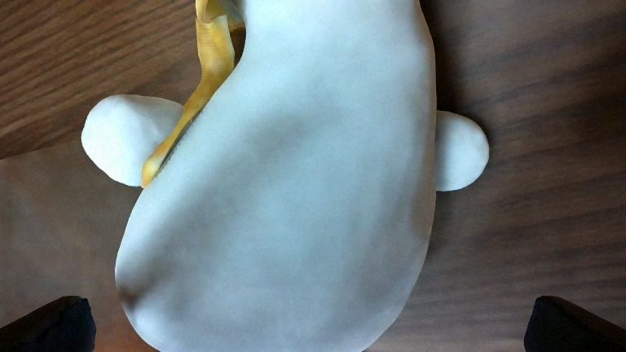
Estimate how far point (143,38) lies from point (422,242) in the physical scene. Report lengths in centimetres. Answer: Around 12.8 centimetres.
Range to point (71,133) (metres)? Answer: Point (71,133) sits about 0.198 metres away.
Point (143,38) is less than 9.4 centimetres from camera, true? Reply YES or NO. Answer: NO
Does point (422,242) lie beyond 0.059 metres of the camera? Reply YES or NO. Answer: YES
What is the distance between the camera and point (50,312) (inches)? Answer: About 3.2 inches from the camera.
